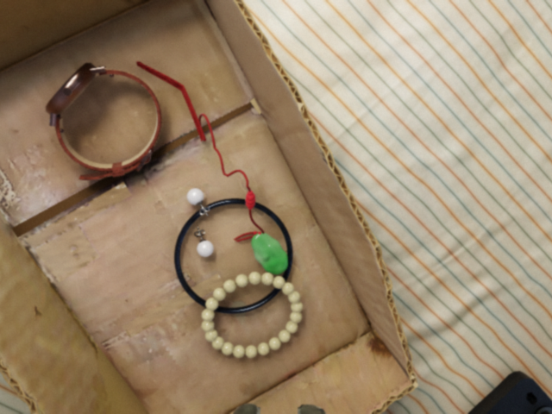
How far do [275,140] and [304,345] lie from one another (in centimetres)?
13.0

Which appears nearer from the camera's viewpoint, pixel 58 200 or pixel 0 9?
pixel 0 9

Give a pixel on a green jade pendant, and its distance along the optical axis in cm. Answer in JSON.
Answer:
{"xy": [271, 257], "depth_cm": 26.7}

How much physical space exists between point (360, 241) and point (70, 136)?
0.166m

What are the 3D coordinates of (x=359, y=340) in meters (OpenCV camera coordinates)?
(0.054, 0.086, 0.288)

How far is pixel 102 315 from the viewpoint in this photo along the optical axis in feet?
0.868

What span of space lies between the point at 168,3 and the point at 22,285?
0.167 metres

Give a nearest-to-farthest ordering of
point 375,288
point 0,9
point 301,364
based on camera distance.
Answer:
point 0,9, point 375,288, point 301,364

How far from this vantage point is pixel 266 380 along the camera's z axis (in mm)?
285

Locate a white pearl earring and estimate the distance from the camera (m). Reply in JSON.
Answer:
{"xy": [206, 249], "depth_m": 0.258}

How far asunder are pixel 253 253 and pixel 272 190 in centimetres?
4.0

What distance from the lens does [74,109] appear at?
0.247 m

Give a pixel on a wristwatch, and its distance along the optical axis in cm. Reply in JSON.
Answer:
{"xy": [73, 86], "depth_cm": 21.6}

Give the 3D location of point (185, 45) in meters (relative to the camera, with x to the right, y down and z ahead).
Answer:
(-0.050, -0.089, 0.250)

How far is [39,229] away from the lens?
25.3 cm

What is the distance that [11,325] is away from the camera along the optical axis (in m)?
0.218

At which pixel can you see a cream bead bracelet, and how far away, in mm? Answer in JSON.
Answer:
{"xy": [239, 353], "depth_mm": 271}

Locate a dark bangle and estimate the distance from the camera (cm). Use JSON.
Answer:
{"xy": [178, 255], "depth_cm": 26.0}

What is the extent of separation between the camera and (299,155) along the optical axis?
24.1cm

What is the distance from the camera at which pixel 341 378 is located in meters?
0.267

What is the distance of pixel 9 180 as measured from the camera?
24.8 cm

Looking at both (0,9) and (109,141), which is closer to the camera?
(0,9)
